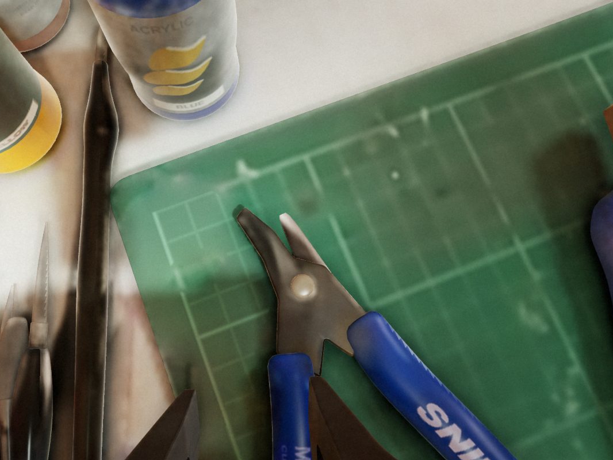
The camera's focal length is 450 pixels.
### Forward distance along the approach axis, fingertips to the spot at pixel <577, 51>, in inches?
I'd say 2.9 inches.

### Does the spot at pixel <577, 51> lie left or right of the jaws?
Right, judging by the image.

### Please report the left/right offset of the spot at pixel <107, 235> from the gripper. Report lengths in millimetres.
Maybe 43 millimetres to the left.

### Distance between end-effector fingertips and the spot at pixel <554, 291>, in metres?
About 0.095 metres from the spot at pixel <554, 291>.

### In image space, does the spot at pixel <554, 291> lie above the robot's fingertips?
Yes.

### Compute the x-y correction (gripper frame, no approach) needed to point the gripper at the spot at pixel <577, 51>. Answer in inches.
It's 4.2 inches to the right and 3.1 inches up.

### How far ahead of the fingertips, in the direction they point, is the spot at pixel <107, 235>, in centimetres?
About 3.9 centimetres.

